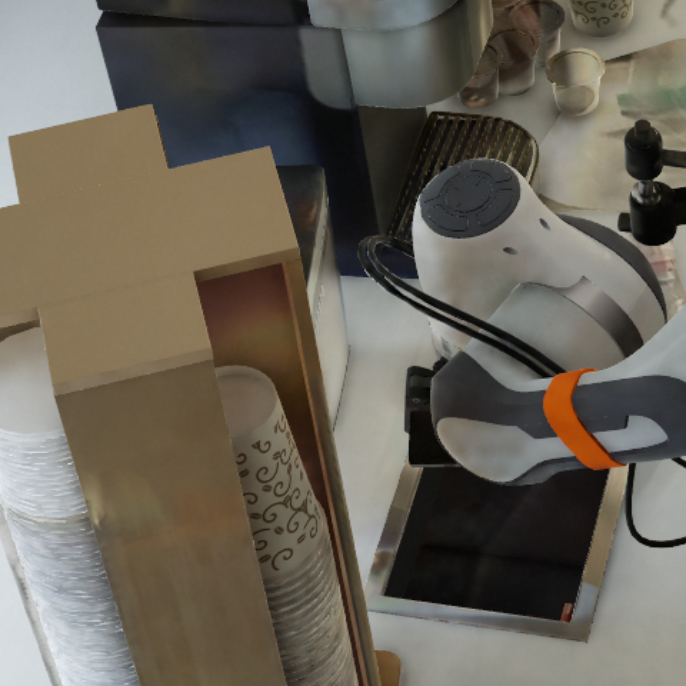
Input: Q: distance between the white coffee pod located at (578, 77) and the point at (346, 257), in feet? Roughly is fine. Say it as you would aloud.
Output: One foot
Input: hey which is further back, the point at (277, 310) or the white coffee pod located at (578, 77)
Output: The white coffee pod located at (578, 77)
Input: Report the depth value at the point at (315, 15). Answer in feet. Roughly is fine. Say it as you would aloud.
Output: Seven feet
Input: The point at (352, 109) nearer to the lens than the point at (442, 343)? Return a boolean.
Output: False
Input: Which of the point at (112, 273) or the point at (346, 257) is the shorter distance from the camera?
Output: The point at (112, 273)
